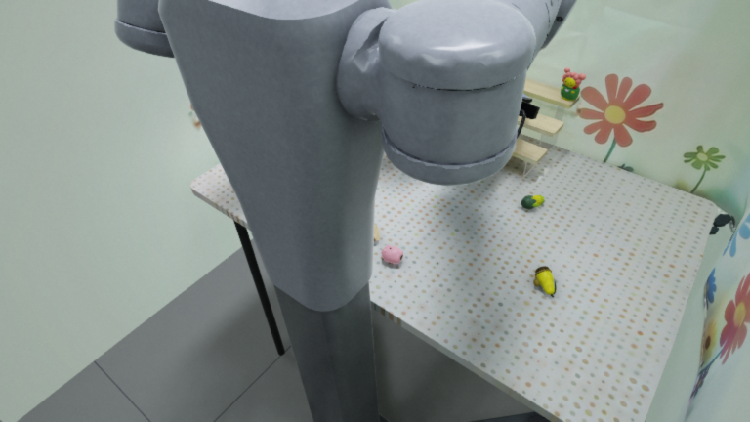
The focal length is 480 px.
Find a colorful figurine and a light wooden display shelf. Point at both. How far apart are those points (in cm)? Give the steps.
Colorful figurine: at (570, 85), depth ≈ 102.8 cm
Light wooden display shelf: at (530, 149), depth ≈ 106.7 cm
Difference in the image plane ≈ 15.1 cm
Depth difference = 106.7 − 102.8 = 3.9 cm
Total distance = √(difference in the image plane² + depth difference²) = √(15.1² + 3.9²) = 15.6 cm
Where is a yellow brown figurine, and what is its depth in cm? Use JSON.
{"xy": [540, 278], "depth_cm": 85.4}
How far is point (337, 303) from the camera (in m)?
0.654
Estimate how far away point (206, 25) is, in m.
0.420
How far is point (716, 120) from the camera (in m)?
0.938
